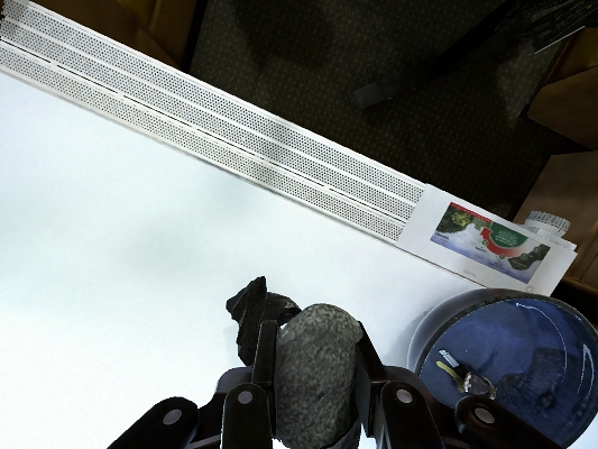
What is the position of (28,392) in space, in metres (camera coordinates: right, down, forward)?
(-0.349, 0.216, 0.325)

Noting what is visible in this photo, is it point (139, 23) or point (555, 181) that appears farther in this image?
point (555, 181)

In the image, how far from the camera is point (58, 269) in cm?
29.8

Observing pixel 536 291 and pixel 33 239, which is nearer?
pixel 33 239

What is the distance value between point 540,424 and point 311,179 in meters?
0.409

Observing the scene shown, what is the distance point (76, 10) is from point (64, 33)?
11.2 centimetres

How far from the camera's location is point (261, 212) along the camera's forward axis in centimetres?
29.1

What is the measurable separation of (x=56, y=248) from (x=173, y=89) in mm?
291

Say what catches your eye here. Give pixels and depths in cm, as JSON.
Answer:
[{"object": "keys", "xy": [467, 378], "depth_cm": 30.0}]

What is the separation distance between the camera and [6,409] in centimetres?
32.9

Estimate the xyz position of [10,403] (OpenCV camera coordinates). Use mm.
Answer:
(-376, 233, 328)

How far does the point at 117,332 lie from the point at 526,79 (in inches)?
56.18

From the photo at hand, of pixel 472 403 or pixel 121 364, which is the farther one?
pixel 121 364

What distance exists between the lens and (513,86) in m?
0.998

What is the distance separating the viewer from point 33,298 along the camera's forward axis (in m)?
0.303

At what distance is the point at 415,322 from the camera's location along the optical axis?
31.7 centimetres

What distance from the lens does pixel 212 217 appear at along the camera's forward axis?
291 mm

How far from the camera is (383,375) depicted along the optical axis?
8.6 centimetres
